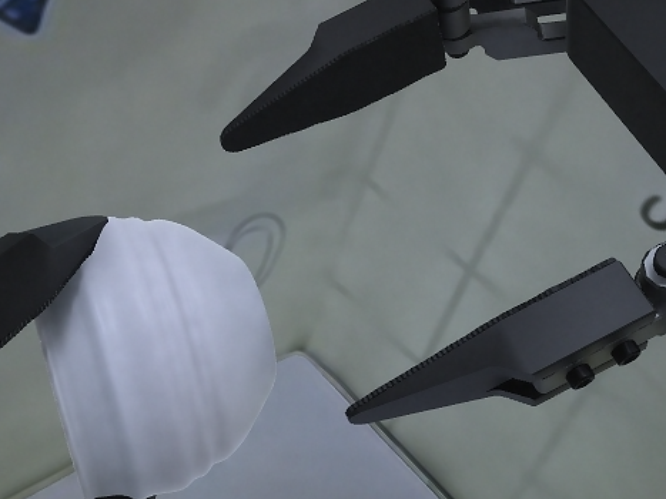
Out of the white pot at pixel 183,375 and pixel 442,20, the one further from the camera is pixel 442,20.
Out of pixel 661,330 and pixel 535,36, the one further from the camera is pixel 535,36.
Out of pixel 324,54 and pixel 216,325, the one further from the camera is pixel 324,54.
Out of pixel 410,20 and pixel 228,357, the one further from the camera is pixel 410,20.
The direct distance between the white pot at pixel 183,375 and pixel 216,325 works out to 12 mm.
